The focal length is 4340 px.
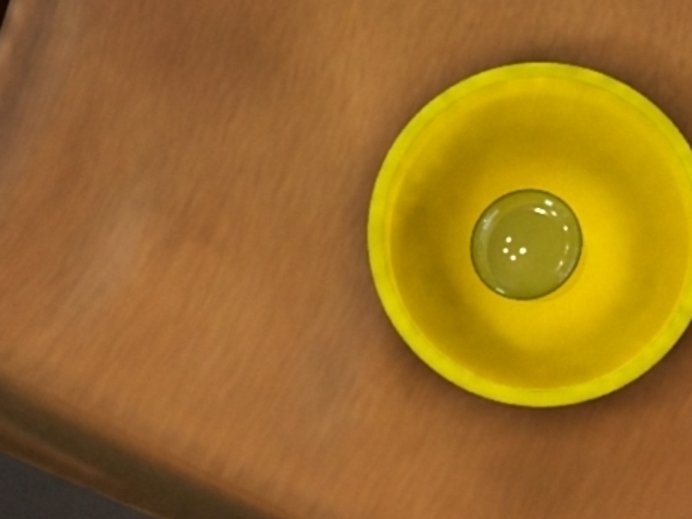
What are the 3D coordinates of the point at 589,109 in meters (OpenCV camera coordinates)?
(0.043, -0.026, 0.770)

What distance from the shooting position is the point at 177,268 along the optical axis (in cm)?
78.2

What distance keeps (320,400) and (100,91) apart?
2.70 inches

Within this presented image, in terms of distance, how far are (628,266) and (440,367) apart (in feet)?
0.16

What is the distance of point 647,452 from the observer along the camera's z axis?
778 mm

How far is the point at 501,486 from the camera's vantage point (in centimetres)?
77.8

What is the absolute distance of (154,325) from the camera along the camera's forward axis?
2.565 ft

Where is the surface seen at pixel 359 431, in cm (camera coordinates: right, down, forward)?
(0.2, 3.1, 77.6)

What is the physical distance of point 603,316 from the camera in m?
0.78

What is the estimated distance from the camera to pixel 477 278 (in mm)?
780

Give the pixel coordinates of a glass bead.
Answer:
(514, 246)

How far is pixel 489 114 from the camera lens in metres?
0.77

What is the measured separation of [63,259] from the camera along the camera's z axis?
0.79 metres
